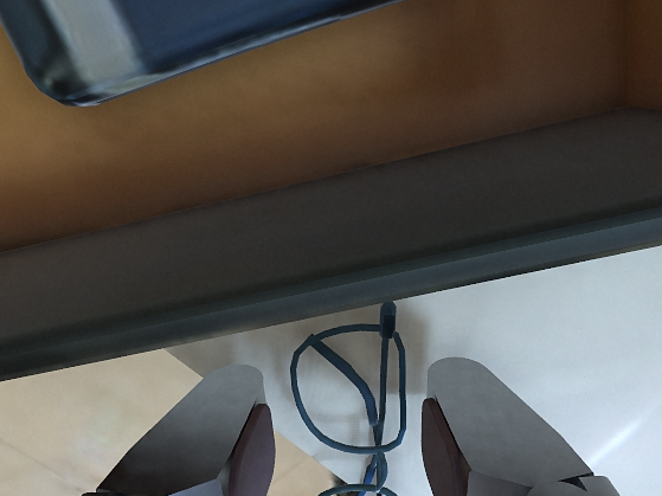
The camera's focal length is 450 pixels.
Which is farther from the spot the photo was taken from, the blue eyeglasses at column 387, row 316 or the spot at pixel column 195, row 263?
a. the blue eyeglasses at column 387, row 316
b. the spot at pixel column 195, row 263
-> a
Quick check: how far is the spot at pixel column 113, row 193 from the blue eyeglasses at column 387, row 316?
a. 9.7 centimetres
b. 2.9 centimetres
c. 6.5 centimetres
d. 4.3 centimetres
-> a
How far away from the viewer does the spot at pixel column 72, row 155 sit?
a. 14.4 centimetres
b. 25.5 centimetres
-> a
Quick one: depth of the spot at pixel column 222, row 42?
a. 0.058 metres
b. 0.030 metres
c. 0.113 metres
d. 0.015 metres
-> c
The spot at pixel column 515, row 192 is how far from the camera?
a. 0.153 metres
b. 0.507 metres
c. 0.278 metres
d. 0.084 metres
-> d
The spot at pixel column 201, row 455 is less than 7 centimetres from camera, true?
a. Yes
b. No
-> b
